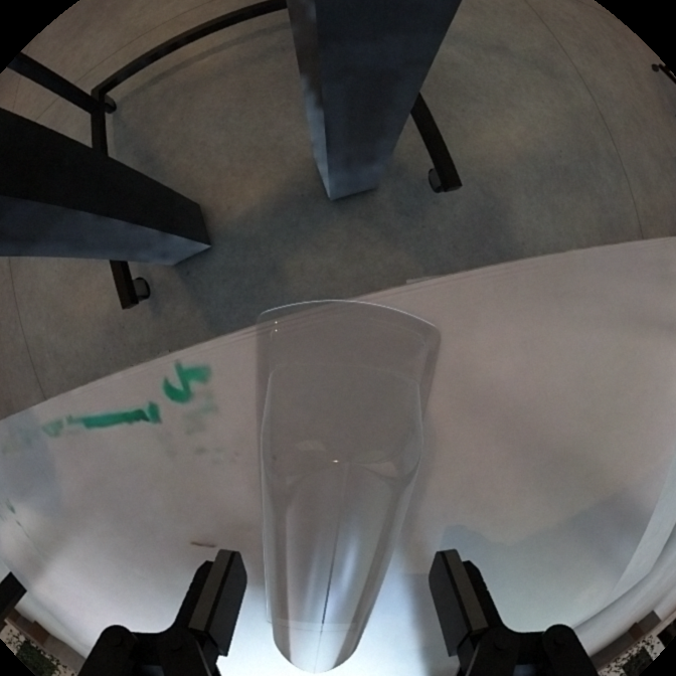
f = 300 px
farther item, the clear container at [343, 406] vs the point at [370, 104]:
the point at [370, 104]
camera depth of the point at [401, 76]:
28 cm
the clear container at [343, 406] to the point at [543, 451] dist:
10 cm
